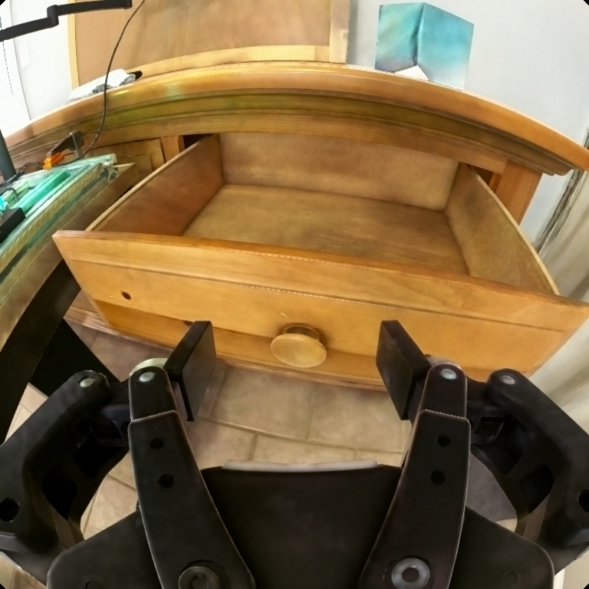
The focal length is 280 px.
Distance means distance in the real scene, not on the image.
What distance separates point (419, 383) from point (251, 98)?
1.279ft

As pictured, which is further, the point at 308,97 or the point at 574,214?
the point at 574,214

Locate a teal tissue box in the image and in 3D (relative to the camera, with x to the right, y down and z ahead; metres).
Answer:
[429,54], at (0.194, -0.347, 0.273)

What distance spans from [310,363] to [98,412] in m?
0.181

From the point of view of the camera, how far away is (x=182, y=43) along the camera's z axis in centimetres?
50.4

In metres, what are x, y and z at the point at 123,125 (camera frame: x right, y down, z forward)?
(-0.298, -0.295, 0.373)

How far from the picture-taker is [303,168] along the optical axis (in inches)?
20.49

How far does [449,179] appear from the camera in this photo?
0.467m

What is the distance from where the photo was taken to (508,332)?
185 millimetres

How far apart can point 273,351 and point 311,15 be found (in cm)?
72.6

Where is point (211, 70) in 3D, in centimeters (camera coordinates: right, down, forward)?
(-10.8, -29.2, 27.9)

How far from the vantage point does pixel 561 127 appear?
50.4cm

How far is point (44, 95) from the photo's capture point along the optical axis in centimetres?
67.5

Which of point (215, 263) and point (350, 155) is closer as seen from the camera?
point (215, 263)

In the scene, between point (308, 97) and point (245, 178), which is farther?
point (245, 178)

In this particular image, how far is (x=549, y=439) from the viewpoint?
40 millimetres

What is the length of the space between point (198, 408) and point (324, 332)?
149 mm

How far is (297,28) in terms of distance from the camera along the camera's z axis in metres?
0.462
